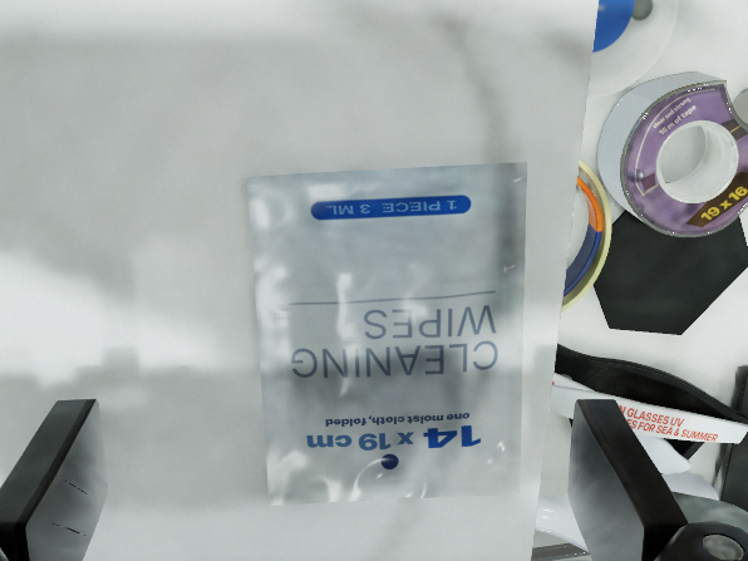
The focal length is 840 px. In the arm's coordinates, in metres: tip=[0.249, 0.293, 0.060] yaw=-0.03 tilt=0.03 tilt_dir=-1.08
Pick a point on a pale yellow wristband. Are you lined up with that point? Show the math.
Pale yellow wristband: at (593, 181)
Spot straight below the gripper: (337, 362)
Gap right in the picture ≈ 0.094 m
Gap up in the picture ≈ -0.001 m
Picture right, in the arm's axes = (cos(yaw), sin(yaw)) = (cos(-0.03), sin(-0.03)) = (1.000, -0.030)
Picture up, in the arm's axes = (-sin(yaw), cos(yaw)) = (0.030, 1.000)
Move = gap right × picture right + gap up × picture up = 0.094 × (1.000, -0.030) + (-0.001) × (0.030, 1.000) = (0.094, -0.004) m
Goal = tip + move = (0.249, 0.293) + (0.094, -0.004) = (0.343, 0.289) m
Length of the move = √(0.094² + (-0.004)²) = 0.094 m
Lined up (within 0.02 m)? 0.094 ≥ 0.02, so no
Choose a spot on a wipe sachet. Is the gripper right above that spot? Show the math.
Wipe sachet: at (357, 385)
Spot straight below the gripper: (337, 362)
Gap right in the picture ≈ 0.004 m
Gap up in the picture ≈ -0.006 m
Picture right, in the arm's axes = (cos(yaw), sin(yaw)) = (cos(-0.03), sin(-0.03)) = (1.000, -0.030)
Picture up, in the arm's axes = (-sin(yaw), cos(yaw)) = (0.030, 1.000)
Move = gap right × picture right + gap up × picture up = 0.004 × (1.000, -0.030) + (-0.006) × (0.030, 1.000) = (0.004, -0.006) m
Goal = tip + move = (0.249, 0.293) + (0.004, -0.006) = (0.253, 0.287) m
Length of the move = √(0.004² + (-0.006)²) = 0.007 m
Lined up (within 0.02 m)? 0.007 < 0.02, so yes
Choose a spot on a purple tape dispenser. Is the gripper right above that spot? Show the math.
Purple tape dispenser: at (668, 97)
Spot straight below the gripper: (337, 362)
Gap right in the picture ≈ 0.112 m
Gap up in the picture ≈ 0.032 m
Picture right, in the arm's axes = (cos(yaw), sin(yaw)) = (cos(-0.03), sin(-0.03)) = (1.000, -0.030)
Picture up, in the arm's axes = (-sin(yaw), cos(yaw)) = (0.030, 1.000)
Move = gap right × picture right + gap up × picture up = 0.112 × (1.000, -0.030) + 0.032 × (0.030, 1.000) = (0.113, 0.029) m
Goal = tip + move = (0.249, 0.293) + (0.113, 0.029) = (0.362, 0.322) m
Length of the move = √(0.113² + 0.029²) = 0.117 m
Lined up (within 0.02 m)? 0.117 ≥ 0.02, so no
